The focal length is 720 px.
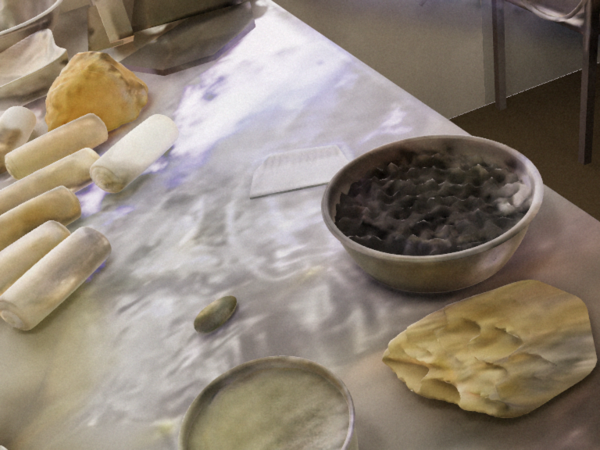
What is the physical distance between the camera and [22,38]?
5.547 feet

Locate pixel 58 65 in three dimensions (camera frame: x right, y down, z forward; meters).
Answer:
(-0.506, -0.335, 1.519)

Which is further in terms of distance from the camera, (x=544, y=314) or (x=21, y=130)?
(x=21, y=130)

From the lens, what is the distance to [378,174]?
975 mm

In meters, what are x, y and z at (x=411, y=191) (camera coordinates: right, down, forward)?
(0.143, -0.043, 0.930)

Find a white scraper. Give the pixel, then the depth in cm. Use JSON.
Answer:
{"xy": [294, 175], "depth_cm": 110.7}

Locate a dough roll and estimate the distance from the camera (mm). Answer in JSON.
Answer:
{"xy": [86, 258], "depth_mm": 976}

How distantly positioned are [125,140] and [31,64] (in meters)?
0.573

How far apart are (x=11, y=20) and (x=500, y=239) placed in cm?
161.0

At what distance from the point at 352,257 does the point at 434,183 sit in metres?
0.155

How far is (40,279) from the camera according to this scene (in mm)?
933

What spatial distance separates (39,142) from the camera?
4.108ft

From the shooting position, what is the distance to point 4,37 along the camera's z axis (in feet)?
5.439

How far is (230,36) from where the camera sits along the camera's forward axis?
1.598m

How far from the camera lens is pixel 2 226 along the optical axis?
105.7 cm

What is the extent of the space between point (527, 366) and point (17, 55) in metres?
1.364

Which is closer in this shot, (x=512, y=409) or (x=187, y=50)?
(x=512, y=409)

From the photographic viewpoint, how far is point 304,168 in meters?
1.118
